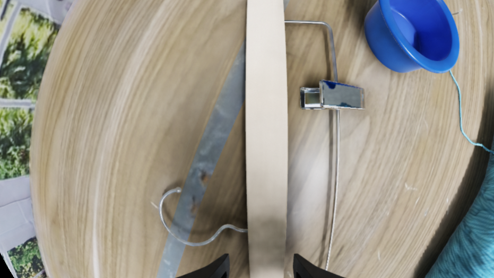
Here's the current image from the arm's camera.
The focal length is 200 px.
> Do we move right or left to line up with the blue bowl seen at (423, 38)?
right
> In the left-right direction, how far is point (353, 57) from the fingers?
7.3 cm right
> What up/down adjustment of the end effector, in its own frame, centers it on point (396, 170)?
6.1 cm up
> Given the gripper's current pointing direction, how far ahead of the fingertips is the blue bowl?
around 0.7 cm
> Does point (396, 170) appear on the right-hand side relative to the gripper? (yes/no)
yes
